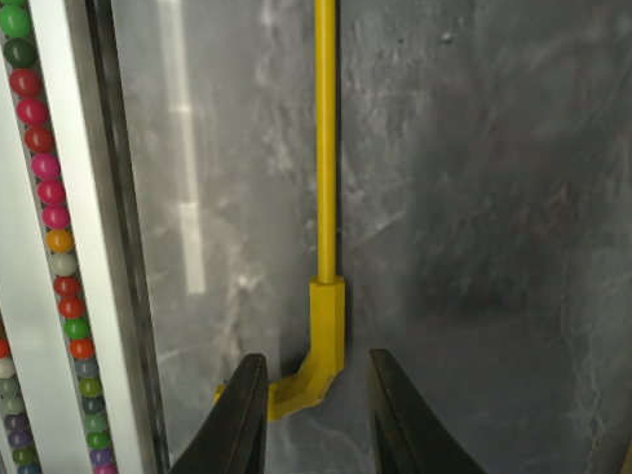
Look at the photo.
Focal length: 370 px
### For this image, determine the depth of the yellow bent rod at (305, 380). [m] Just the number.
0.11

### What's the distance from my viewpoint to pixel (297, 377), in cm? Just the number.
12

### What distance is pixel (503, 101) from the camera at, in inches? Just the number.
4

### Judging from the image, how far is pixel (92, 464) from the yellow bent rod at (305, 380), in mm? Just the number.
98

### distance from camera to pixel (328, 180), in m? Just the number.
0.10

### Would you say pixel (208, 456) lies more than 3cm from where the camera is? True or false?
true

